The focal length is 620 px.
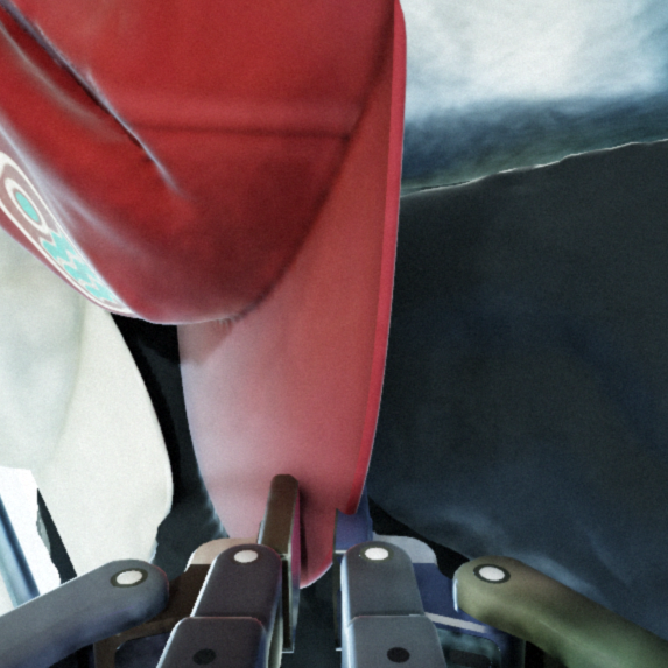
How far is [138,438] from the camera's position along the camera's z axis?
243mm

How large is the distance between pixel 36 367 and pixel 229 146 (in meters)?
0.17

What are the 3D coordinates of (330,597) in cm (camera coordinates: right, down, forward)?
(-0.1, 7.3, 17.2)

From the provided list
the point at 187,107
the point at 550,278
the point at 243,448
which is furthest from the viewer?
the point at 243,448

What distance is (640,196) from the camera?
0.12 meters

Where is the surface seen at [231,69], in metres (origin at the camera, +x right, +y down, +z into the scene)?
(-0.017, -0.044, 0.103)

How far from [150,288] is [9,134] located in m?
0.04

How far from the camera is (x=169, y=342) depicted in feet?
0.91

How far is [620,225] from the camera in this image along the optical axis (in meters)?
0.12

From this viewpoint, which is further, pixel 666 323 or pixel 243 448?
pixel 243 448

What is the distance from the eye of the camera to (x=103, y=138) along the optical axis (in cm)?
12.3

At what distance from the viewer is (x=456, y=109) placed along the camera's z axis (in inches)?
5.49

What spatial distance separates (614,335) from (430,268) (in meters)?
0.04

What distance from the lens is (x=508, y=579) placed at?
0.321 ft

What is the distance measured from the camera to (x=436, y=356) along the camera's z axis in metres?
0.15

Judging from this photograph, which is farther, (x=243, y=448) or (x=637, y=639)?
(x=243, y=448)

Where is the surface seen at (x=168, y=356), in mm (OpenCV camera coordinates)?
(-74, 10, 278)

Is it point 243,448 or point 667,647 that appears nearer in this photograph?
point 667,647

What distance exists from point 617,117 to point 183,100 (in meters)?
0.08

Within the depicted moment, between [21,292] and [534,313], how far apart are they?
0.19m

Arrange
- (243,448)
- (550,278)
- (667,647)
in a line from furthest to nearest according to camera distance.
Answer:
1. (243,448)
2. (550,278)
3. (667,647)

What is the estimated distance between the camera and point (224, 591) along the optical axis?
0.10 metres
